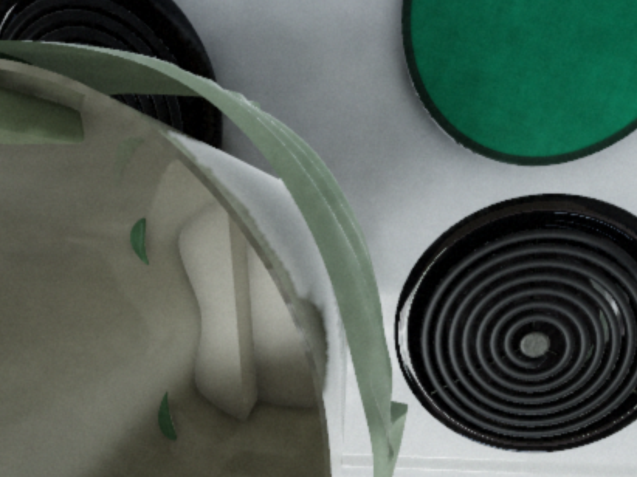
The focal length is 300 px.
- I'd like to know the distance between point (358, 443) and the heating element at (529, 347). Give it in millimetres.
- 196 millimetres
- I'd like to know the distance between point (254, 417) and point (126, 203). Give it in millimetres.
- 221 millimetres
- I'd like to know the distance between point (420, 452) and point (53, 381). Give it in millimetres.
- 305 millimetres
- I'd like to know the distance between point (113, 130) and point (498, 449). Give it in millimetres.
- 376 millimetres
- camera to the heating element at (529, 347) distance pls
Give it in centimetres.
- 23.2 centimetres
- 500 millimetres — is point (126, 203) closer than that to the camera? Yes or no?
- yes
